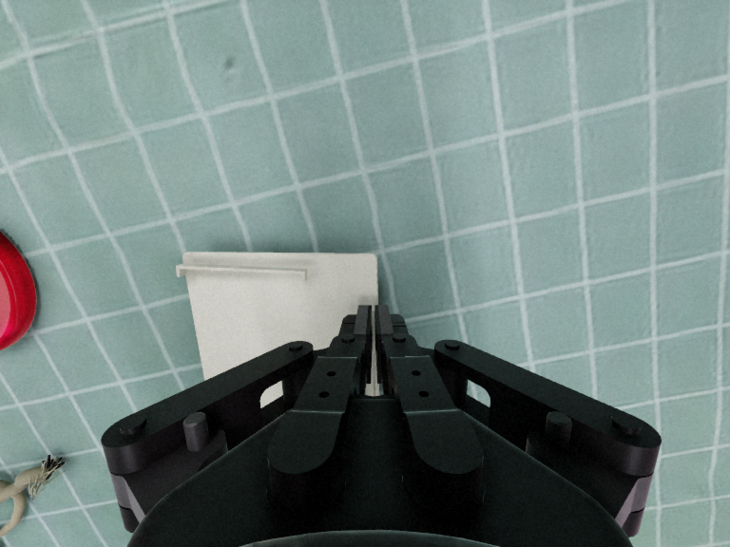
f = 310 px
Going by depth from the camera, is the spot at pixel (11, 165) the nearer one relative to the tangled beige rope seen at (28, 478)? yes
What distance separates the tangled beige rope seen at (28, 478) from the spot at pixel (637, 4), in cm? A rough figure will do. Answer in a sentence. Between the tangled beige rope seen at (28, 478) and the spot at pixel (637, 4), the distance is 46 centimetres.
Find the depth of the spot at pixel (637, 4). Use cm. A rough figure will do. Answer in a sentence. Relative to the camera, the spot at pixel (637, 4) sits at a depth of 15 centimetres.
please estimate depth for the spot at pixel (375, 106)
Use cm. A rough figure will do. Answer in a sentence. The spot at pixel (375, 106) lies at roughly 16 centimetres from the camera.
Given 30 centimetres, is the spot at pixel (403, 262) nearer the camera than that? yes
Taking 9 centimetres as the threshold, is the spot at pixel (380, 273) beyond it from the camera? yes
